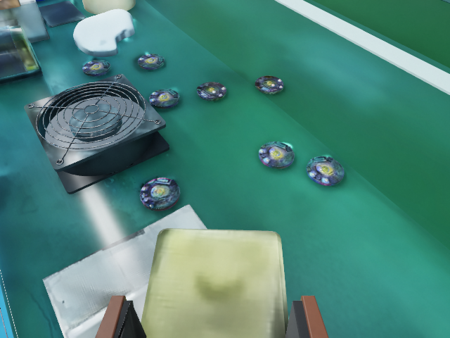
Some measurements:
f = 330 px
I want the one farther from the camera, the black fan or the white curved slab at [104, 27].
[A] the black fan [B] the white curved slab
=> [B] the white curved slab
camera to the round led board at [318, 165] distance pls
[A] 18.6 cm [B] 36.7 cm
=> [B] 36.7 cm
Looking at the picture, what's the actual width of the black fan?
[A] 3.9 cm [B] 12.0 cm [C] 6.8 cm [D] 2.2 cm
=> [B] 12.0 cm
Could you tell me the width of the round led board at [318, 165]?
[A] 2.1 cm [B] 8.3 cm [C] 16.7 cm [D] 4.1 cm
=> [D] 4.1 cm
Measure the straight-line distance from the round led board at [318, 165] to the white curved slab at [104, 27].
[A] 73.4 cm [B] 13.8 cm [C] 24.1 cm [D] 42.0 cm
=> [D] 42.0 cm
